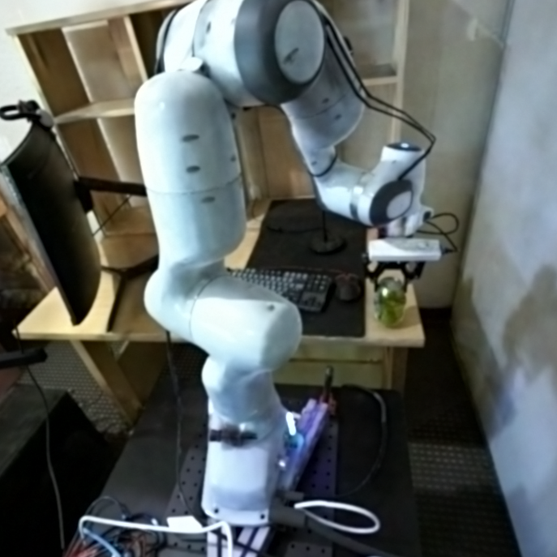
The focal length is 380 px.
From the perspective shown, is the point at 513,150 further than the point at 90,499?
No

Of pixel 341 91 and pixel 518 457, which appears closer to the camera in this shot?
pixel 341 91

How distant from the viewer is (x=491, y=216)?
1.382 m

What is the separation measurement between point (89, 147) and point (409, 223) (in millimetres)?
1344

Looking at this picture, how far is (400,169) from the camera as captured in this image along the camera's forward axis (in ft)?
2.280

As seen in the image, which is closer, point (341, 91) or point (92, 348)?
point (341, 91)

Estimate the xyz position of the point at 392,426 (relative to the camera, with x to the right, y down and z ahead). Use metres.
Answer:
(0.237, 0.309, 0.785)

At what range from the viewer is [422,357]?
186.5cm

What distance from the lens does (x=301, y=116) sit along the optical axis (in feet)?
1.687

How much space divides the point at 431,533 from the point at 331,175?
1.247m

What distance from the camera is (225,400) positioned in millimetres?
571

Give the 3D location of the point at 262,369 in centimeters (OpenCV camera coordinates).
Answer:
(-2.1, 11.3, 46.7)

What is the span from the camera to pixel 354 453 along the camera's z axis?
0.749 metres

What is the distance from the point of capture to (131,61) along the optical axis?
55.51 inches

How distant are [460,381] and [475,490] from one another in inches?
19.12

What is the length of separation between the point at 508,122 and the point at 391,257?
83.5cm

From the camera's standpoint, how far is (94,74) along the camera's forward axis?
4.880 ft
